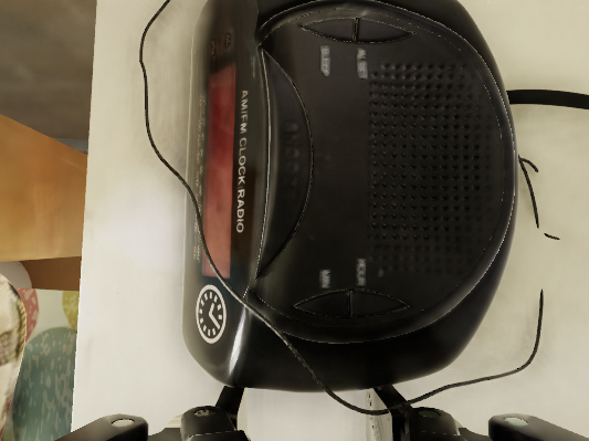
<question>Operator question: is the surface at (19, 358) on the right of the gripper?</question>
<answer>Nope.</answer>
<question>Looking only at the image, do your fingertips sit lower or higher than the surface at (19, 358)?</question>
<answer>Lower.</answer>
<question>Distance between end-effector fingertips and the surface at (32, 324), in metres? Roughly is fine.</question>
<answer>0.35 meters.</answer>
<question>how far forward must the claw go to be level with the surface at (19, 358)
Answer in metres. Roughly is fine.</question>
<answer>0.12 meters.</answer>
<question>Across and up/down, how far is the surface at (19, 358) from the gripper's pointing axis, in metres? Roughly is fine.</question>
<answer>Left by 0.17 meters, down by 0.01 meters.</answer>
